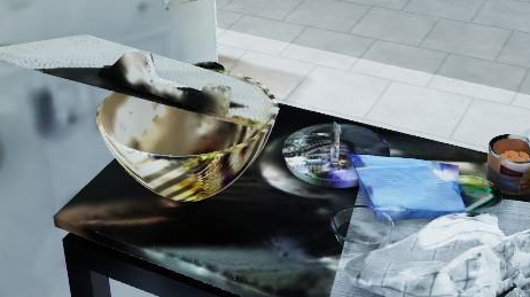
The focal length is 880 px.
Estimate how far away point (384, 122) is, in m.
3.048
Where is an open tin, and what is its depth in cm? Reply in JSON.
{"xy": [508, 184], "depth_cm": 143.6}
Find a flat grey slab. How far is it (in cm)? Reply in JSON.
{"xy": [186, 95], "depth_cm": 142.5}
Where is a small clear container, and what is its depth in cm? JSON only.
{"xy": [373, 224], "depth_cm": 139.1}
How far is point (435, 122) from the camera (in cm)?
303.3
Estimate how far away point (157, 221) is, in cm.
142.7
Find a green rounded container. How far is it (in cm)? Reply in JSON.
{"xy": [482, 196], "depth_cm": 142.6}
